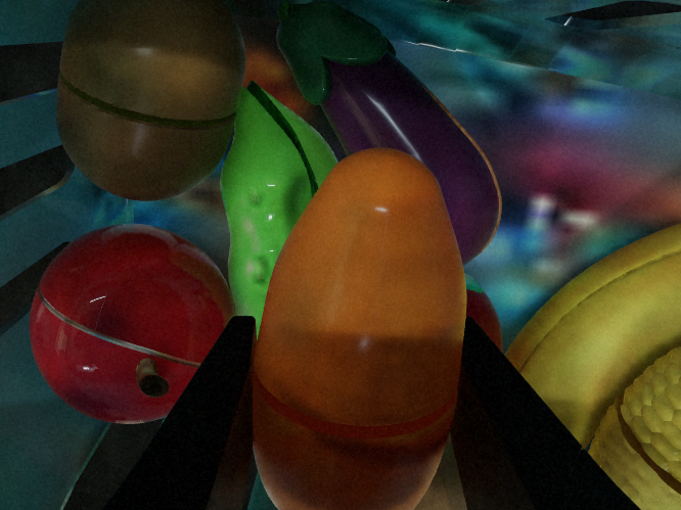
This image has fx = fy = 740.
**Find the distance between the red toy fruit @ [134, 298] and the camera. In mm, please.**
177 millimetres

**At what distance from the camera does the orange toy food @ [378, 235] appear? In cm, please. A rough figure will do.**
10 centimetres

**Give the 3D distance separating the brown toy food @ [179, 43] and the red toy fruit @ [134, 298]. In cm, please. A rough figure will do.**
6 centimetres

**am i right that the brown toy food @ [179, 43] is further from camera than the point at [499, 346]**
no

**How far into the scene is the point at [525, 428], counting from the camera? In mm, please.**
108 millimetres

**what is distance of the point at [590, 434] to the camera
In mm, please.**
200 millimetres

